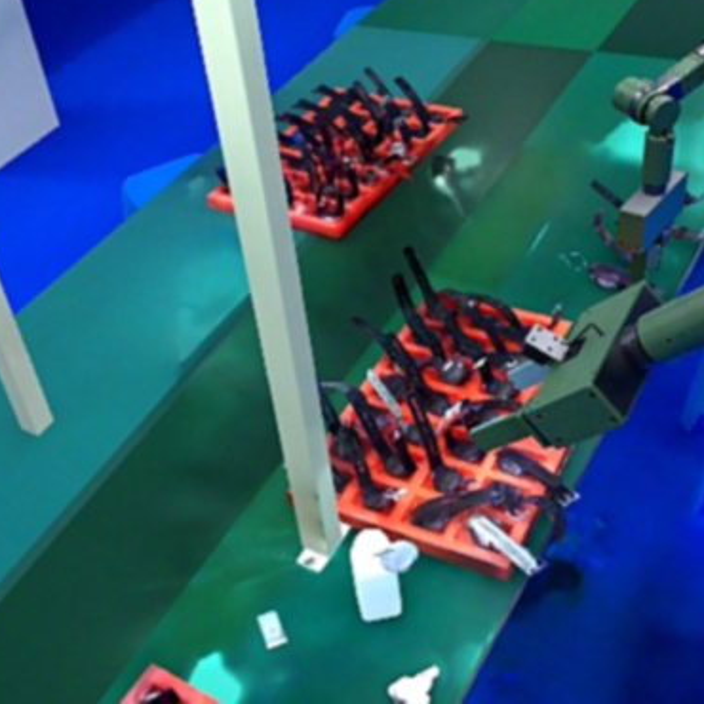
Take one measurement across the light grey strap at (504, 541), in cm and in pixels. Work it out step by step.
Real size ≈ 12.5 cm
Endpoints: (466, 519), (545, 566)
Size in pixels = √((545 − 466)² + (566 − 519)²) = 92 px
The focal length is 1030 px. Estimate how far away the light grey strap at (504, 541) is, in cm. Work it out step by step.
Depth = focal length × real size ÷ size in pixels = 1030 × 12.5 ÷ 92 = 139.9 cm
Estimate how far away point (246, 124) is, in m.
1.010
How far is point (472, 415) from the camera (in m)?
1.461
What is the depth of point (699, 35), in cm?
242.8
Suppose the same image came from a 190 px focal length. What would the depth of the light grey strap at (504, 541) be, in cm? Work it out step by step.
Depth = focal length × real size ÷ size in pixels = 190 × 12.5 ÷ 92 = 25.8 cm
